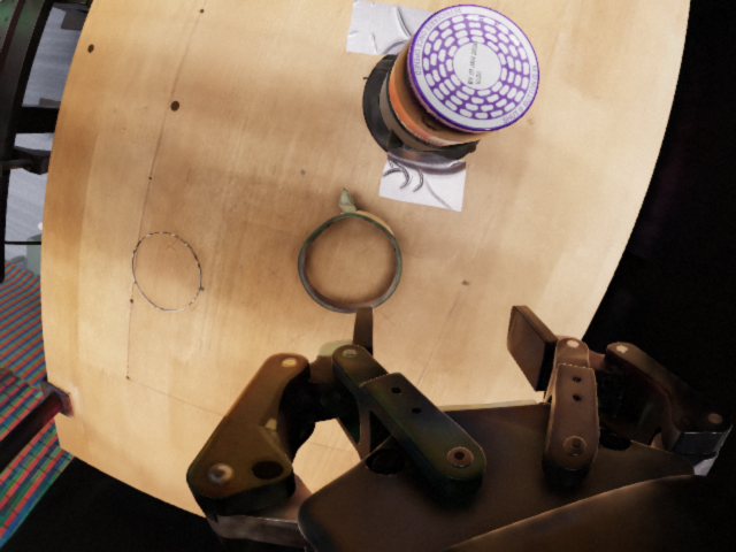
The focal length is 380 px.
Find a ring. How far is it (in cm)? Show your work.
Location: (346, 207)
Edges: (321, 305), (382, 220)
Apparent size = √((382 - 321)² + (305 - 220)²) = 105 px
True size ≈ 8.5 cm
Depth = focal length · true size / apparent size = 380 · 8.5 / 105 = 30.8 cm
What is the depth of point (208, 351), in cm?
35.0
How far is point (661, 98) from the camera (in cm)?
26.9
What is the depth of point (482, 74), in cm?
15.5
